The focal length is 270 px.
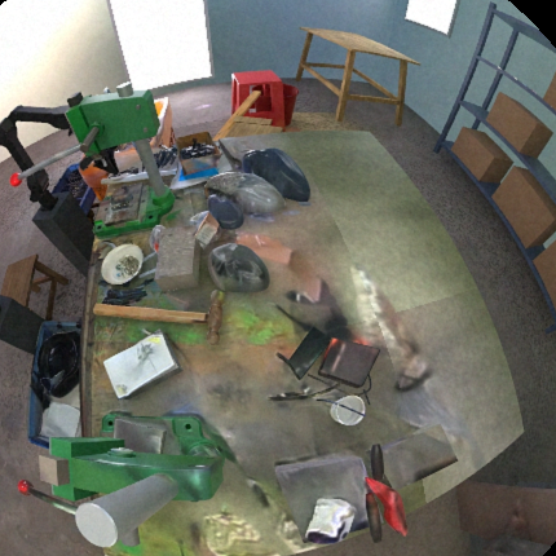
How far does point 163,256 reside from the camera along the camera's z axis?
555 mm

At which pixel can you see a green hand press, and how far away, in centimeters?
(115, 122), 43.0 centimeters

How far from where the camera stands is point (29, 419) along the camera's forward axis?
500 millimetres

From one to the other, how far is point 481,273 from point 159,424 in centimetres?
179.8

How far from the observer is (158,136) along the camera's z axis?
0.859m

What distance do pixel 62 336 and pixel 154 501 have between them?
0.782 meters

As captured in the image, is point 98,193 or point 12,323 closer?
point 12,323

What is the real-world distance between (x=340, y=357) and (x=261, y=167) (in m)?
0.552

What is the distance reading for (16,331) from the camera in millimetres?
550

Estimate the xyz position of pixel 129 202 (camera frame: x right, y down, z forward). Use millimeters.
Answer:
(-415, -222, 657)

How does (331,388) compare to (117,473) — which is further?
(331,388)

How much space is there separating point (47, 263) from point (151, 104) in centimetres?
141.6

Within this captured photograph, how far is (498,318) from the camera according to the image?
47.14 inches

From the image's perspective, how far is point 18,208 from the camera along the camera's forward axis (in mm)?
1468

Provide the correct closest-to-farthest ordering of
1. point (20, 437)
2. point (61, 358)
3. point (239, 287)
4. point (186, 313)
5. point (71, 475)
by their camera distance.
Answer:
1. point (71, 475)
2. point (186, 313)
3. point (239, 287)
4. point (61, 358)
5. point (20, 437)

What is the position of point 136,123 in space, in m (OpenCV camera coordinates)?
(-0.294, -0.339, 0.450)

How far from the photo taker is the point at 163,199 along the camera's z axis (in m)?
0.657

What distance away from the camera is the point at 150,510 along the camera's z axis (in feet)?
0.420
